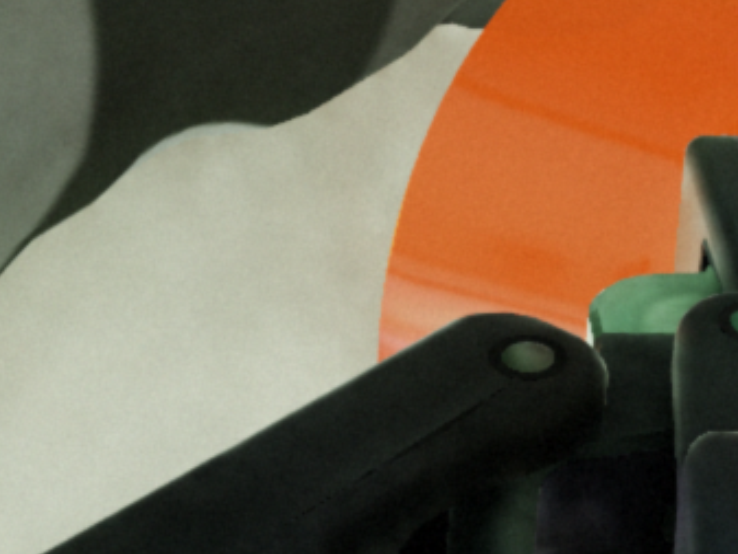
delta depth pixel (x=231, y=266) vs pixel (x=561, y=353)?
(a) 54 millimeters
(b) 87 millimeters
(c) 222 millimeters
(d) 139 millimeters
(d)
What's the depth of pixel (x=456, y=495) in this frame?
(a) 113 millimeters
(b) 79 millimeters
(a)
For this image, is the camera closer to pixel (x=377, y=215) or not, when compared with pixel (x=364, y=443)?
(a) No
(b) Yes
(a)
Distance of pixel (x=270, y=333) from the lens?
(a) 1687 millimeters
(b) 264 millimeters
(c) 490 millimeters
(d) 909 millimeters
(b)
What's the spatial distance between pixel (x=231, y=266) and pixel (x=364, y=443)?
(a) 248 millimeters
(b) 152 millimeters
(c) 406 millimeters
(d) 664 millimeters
(b)
